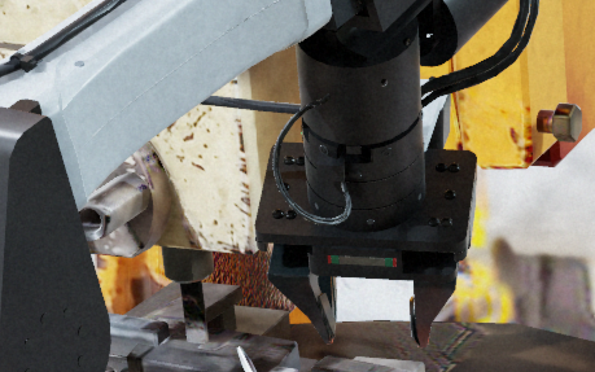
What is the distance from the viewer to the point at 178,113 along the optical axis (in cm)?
110.8

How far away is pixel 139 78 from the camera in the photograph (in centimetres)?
108.5

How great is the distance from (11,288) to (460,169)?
1.113 ft

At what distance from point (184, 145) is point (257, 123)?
0.139 feet

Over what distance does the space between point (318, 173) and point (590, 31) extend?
375 millimetres

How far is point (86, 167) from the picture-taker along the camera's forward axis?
1.061 meters

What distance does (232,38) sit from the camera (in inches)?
44.25

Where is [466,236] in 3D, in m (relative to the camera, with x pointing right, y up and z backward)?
(0.080, -0.024, -1.263)

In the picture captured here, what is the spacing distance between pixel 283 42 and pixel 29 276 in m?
0.182

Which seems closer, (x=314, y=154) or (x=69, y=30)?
(x=69, y=30)

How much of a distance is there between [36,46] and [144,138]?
58mm

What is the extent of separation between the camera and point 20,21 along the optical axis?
151.5 centimetres

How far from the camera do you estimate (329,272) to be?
4.210 ft

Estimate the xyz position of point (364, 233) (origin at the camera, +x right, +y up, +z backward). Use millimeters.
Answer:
(32, -23, -1268)

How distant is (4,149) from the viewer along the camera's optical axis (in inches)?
39.79

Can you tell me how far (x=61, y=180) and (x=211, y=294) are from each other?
0.726 meters

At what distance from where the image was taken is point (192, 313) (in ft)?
5.361

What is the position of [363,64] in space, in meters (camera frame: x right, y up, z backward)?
(0.030, 0.055, -1.200)

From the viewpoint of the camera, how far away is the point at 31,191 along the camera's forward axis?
3.345ft
